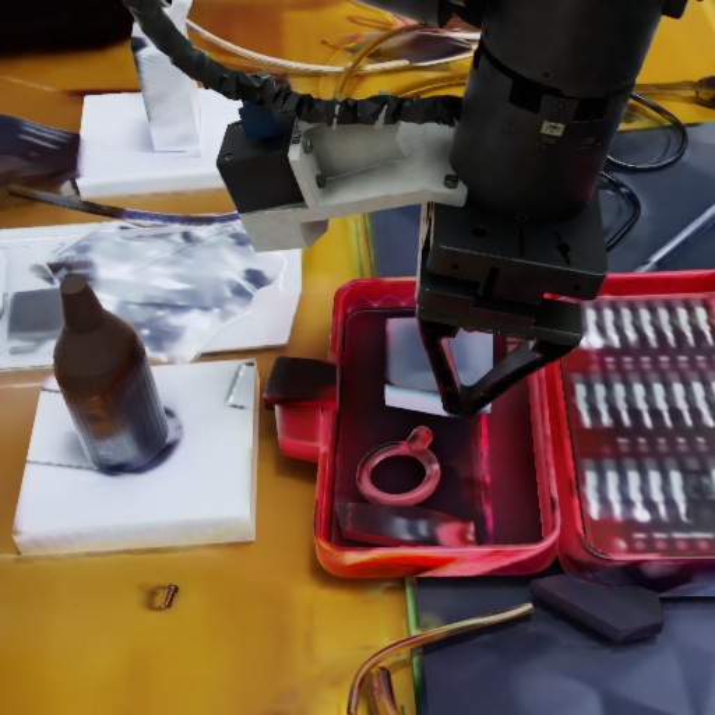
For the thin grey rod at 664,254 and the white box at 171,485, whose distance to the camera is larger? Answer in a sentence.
Of the pair the thin grey rod at 664,254 and the white box at 171,485, the one farther out is the thin grey rod.
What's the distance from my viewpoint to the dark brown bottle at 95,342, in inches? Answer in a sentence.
The distance from the camera to the dark brown bottle at 95,342 is 16.3 in.
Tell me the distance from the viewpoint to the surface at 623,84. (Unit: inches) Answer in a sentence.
As far as I can tell, the surface at 623,84 is 14.0 in from the camera.
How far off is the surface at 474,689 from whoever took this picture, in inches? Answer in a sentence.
The surface at 474,689 is at a depth of 15.3 in.
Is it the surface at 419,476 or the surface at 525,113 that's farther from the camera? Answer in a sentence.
Comparing the surface at 525,113 and the surface at 419,476, the more distant object is the surface at 419,476.
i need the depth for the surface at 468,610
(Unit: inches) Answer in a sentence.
The camera depth at the surface at 468,610 is 16.2 in.
